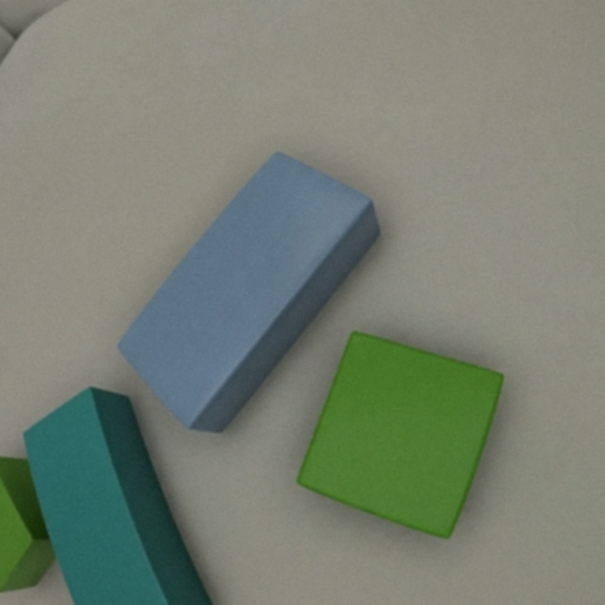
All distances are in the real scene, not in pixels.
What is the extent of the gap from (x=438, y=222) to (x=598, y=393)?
2.01 inches

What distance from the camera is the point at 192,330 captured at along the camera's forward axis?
8.4cm

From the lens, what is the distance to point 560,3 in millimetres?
105

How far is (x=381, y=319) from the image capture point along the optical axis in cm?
8.9

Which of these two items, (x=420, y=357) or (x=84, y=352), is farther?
(x=84, y=352)

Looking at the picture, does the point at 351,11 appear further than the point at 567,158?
Yes

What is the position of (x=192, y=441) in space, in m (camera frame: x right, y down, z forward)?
(-0.025, 0.032, 0.092)

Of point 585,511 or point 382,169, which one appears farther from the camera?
point 382,169

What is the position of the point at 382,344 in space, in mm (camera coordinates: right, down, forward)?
(14, 7, 72)

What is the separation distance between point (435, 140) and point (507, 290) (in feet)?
0.142

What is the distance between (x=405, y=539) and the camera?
0.072 metres

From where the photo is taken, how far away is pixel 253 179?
0.092 metres

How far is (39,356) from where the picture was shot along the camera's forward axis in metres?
0.116

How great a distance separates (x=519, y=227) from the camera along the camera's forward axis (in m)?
0.086

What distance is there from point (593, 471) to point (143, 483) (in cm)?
9.4

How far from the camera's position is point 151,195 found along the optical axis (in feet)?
0.401

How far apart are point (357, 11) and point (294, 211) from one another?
0.316ft
